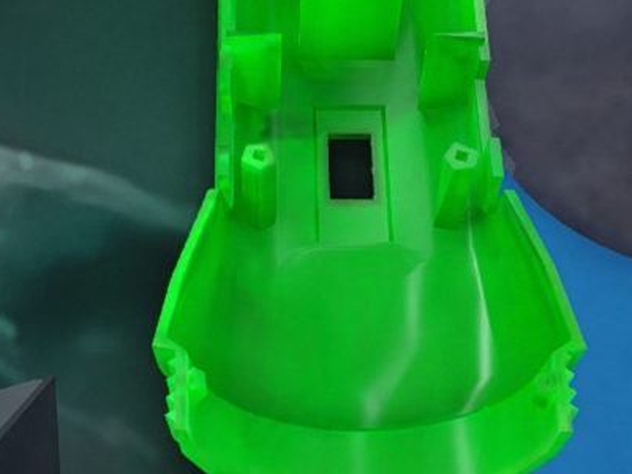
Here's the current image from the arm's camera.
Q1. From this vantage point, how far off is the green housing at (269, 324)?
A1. Approx. 8.0 inches.

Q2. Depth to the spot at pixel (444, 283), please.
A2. Approx. 8.1 inches.

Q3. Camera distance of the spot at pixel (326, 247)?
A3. Approx. 8.1 inches.

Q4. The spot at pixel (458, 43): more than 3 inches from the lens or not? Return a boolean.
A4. True

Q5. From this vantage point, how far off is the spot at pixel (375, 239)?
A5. Approx. 8.2 inches.

